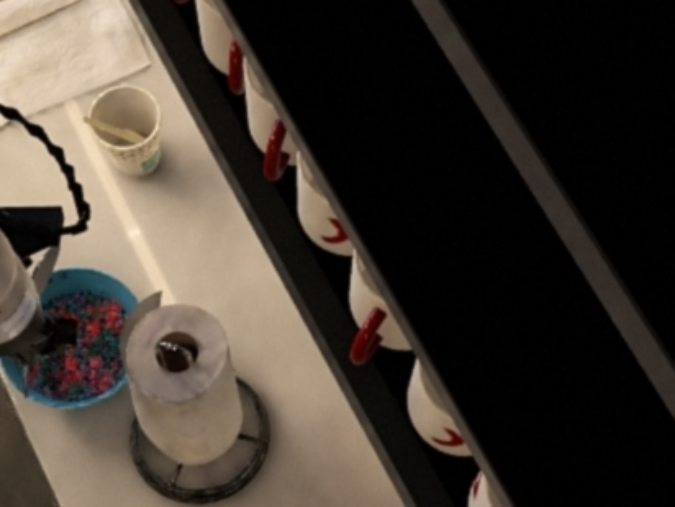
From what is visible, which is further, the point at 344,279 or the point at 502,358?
the point at 344,279

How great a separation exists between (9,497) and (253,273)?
3.264 ft

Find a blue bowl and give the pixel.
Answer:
(128,301)

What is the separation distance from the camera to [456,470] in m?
0.964

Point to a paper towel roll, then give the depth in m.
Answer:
(189, 406), 1.332 m

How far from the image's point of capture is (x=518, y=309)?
712 mm

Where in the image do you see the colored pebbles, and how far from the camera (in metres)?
[72,355], 1.628 metres

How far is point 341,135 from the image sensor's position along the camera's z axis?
2.449 feet

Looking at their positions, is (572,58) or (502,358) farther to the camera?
(502,358)

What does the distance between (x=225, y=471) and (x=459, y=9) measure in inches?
48.79

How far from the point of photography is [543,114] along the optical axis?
42.5 cm

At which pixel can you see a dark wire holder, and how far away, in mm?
[251, 468], 1596 mm

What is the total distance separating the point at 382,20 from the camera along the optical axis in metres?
0.774

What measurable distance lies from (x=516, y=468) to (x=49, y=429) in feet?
3.453

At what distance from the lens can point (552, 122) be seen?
42.4 centimetres

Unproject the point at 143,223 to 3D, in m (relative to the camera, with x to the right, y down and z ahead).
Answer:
(-0.252, -0.039, 1.728)

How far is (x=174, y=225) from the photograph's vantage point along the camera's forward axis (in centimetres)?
172.9

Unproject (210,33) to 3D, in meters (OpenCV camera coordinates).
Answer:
(-0.098, -0.171, 1.024)

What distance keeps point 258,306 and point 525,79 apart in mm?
1278

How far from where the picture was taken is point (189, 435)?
1.437 m
